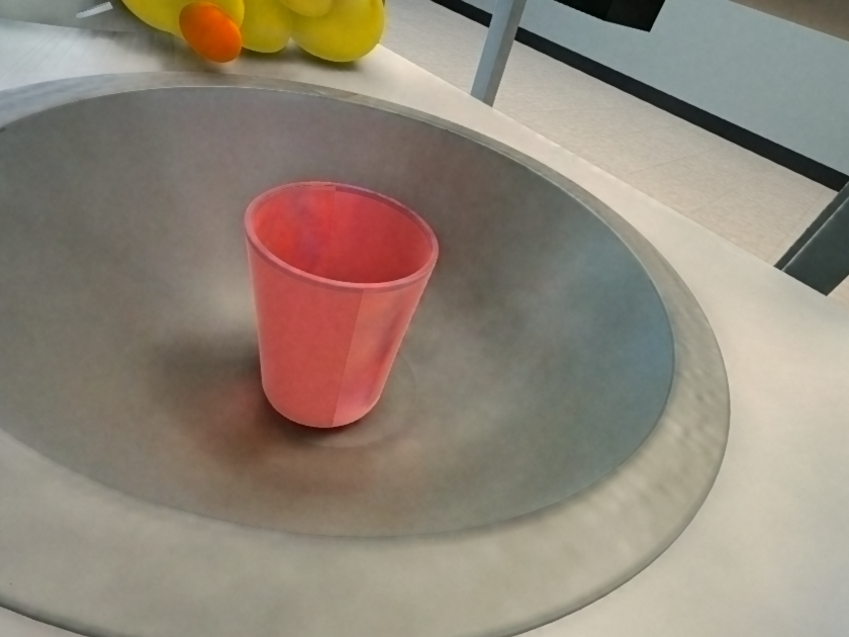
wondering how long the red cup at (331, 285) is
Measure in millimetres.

62

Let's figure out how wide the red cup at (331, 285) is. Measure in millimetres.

37

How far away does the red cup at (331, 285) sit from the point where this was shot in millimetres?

87

